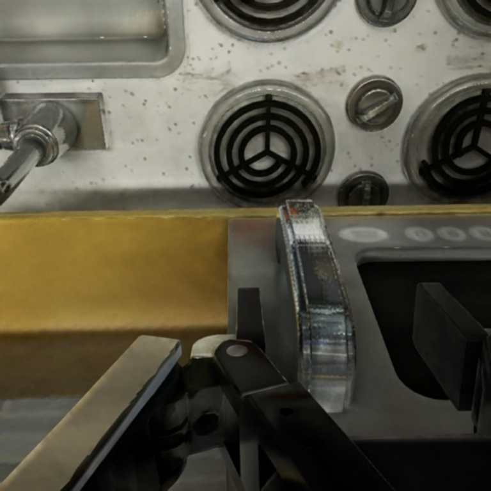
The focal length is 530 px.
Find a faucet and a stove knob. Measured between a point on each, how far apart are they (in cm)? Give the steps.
Faucet: pixel (11, 179), depth ≈ 37.4 cm
Stove knob: pixel (371, 107), depth ≈ 48.7 cm
Offset in the image plane ≈ 29.4 cm
Depth offset = 48.7 - 37.4 = 11.3 cm
Distance = √(offset in the image plane² + depth offset²) = √(29.4² + 11.3²) = 31.5 cm
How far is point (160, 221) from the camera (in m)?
0.28
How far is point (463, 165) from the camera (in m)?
0.53
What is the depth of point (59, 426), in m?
0.09
